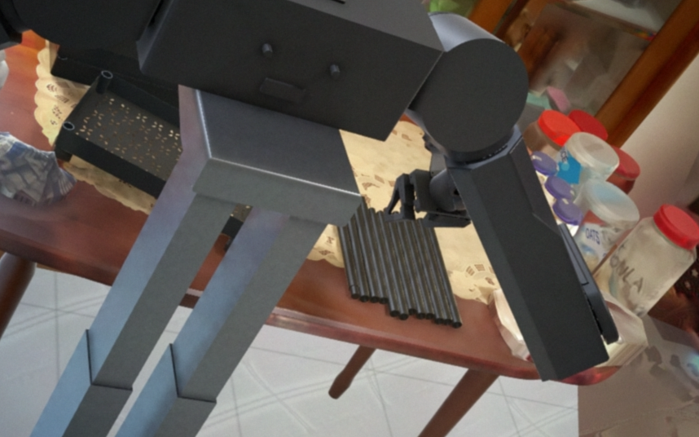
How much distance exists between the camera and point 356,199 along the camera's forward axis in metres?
1.10

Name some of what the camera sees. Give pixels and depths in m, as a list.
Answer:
- black tray (110, 164): 1.743 m
- glass cabinet door (655, 58): 2.528 m
- black leg (353, 289): 1.856 m

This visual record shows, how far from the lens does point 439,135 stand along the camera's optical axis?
1.20 m

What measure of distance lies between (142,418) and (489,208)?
445 mm

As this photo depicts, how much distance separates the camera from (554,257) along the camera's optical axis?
51.80 inches

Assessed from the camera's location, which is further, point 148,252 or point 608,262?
point 608,262

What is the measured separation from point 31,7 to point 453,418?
4.892ft

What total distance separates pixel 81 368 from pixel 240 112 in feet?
1.12

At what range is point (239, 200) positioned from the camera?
3.510 feet

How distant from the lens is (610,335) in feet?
4.58

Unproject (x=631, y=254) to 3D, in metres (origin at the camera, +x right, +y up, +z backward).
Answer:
(0.509, -0.065, -2.151)

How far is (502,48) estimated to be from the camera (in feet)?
3.90

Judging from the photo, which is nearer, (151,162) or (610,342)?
(610,342)

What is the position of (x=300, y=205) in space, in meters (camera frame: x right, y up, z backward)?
(-0.045, 0.012, -1.089)

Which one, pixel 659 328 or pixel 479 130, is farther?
pixel 659 328

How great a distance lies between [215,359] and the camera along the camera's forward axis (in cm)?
122.8

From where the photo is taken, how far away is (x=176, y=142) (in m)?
1.89

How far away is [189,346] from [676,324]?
2.09 metres
